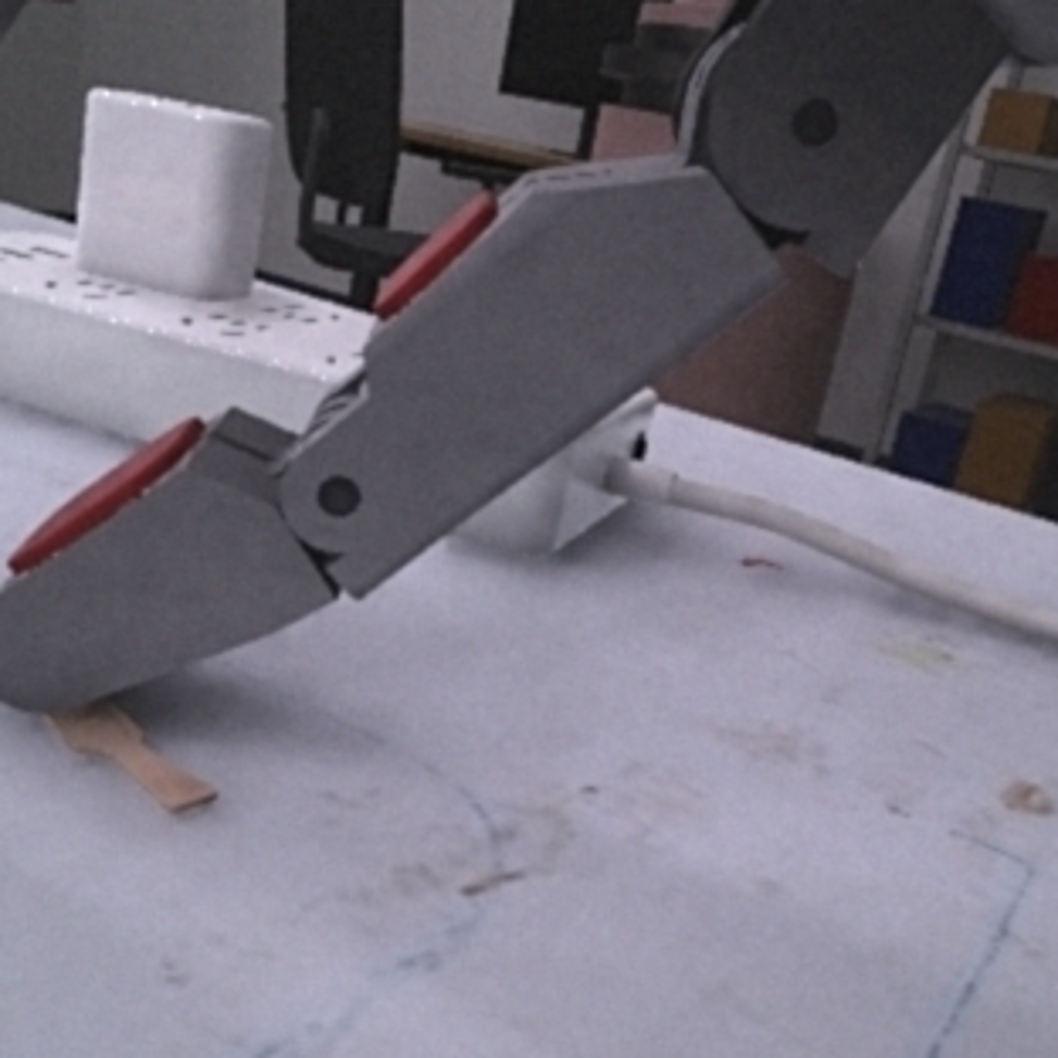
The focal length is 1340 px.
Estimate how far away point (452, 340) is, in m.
0.172
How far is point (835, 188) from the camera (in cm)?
16.7
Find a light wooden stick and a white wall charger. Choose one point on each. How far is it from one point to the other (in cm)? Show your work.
Light wooden stick: at (100, 730), depth ≈ 19.0 cm
White wall charger: at (161, 171), depth ≈ 36.0 cm
Offset in the image plane ≈ 12.8 cm
Depth offset = 36.0 - 19.0 = 17.0 cm
Straight-line distance = √(offset in the image plane² + depth offset²) = √(12.8² + 17.0²) = 21.3 cm
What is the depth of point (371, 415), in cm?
17.5
